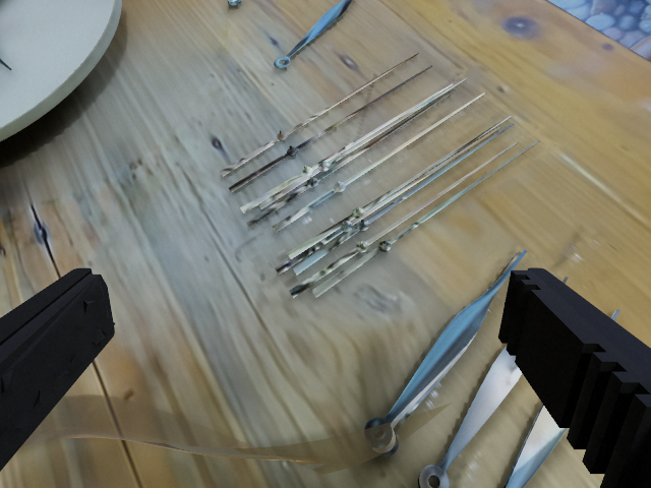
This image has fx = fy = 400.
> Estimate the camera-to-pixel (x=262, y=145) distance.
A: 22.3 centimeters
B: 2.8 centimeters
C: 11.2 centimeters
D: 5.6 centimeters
A
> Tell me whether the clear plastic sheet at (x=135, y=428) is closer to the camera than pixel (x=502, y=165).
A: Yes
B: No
A
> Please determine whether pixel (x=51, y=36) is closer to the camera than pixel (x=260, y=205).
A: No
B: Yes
A
